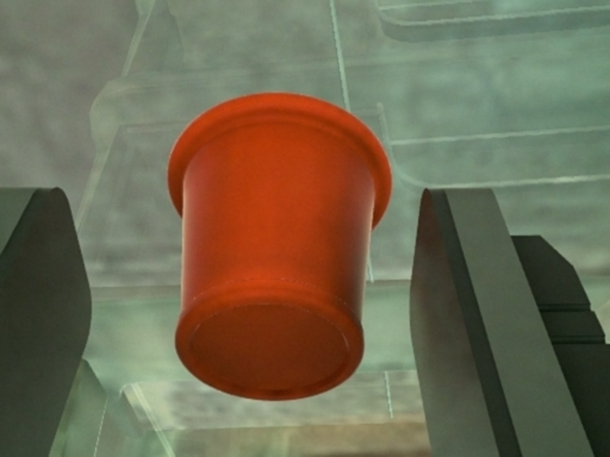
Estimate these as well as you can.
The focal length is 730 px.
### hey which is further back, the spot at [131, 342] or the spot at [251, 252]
The spot at [131, 342]

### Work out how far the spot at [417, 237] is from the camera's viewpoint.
8.4 cm

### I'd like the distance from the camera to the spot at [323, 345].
8.2 cm

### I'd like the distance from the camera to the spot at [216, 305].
7.6 cm

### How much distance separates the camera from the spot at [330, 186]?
8.7 cm

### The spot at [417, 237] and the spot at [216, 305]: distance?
2.5 cm

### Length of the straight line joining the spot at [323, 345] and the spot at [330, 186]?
1.9 cm

